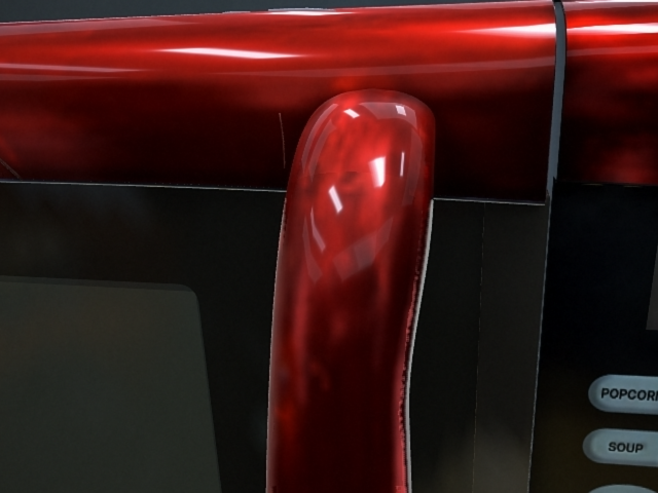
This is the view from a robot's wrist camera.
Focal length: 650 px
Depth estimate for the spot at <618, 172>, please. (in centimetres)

12.3 cm.

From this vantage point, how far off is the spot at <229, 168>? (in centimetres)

12.2 cm.

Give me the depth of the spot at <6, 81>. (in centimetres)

12.6 cm.

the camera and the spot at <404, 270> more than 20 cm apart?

No.

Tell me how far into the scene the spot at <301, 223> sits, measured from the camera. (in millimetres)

96 mm.

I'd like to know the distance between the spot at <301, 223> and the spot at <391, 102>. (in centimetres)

2.6 cm.

